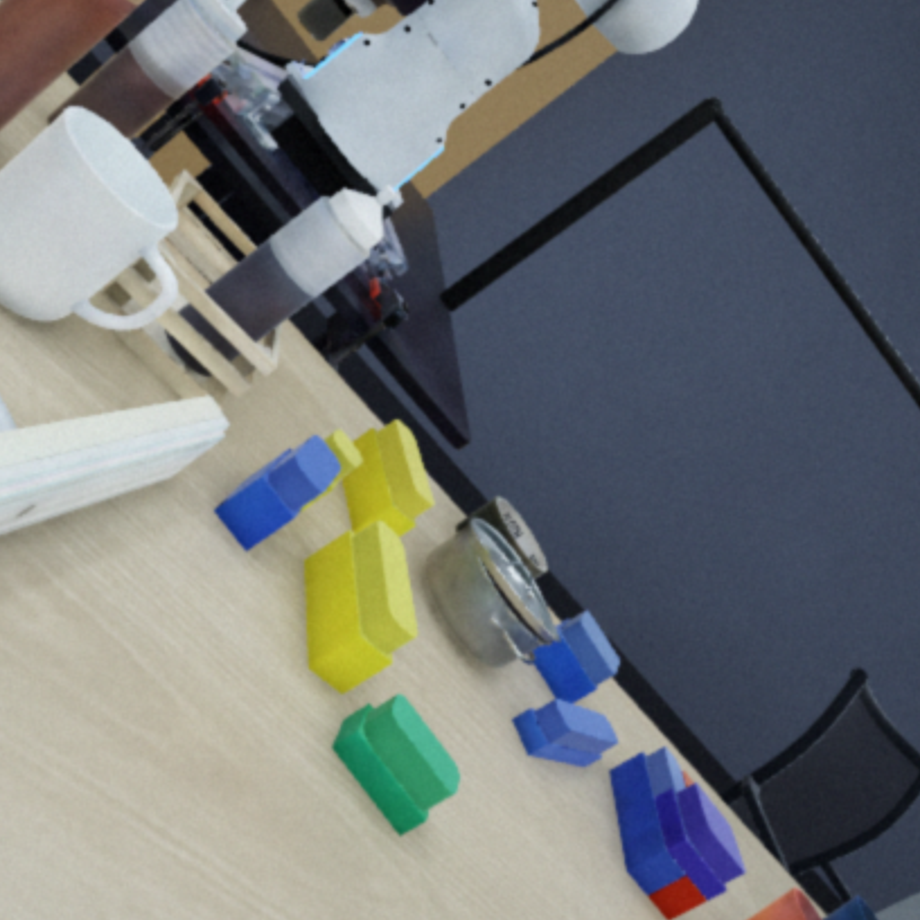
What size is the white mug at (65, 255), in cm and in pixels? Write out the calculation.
Physical size ~ 11.0 cm
Edge pixels: (9, 308), (155, 173)
Apparent size = sqrt((155 - 9)**2 + (308 - 173)**2) = 199 px
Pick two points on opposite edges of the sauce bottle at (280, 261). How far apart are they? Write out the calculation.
Physical size ~ 4.7 cm
Edge pixels: (264, 241), (310, 300)
Apparent size = sqrt((310 - 264)**2 + (300 - 241)**2) = 75 px
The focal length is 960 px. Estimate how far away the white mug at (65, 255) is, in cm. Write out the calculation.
Distance from the camera = focal length * physical size / apparent size = 960 * 11.0 / 199 = 53.1 cm
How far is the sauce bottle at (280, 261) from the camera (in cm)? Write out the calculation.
Distance from the camera = focal length * physical size / apparent size = 960 * 4.7 / 75 = 60.2 cm
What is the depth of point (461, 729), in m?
0.68
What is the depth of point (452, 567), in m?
0.77
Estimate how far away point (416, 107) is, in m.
0.98
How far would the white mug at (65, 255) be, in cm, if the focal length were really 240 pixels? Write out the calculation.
Distance from the camera = focal length * physical size / apparent size = 240 * 11.0 / 199 = 13.3 cm
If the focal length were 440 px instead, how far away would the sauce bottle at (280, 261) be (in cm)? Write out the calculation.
Distance from the camera = focal length * physical size / apparent size = 440 * 4.7 / 75 = 27.6 cm
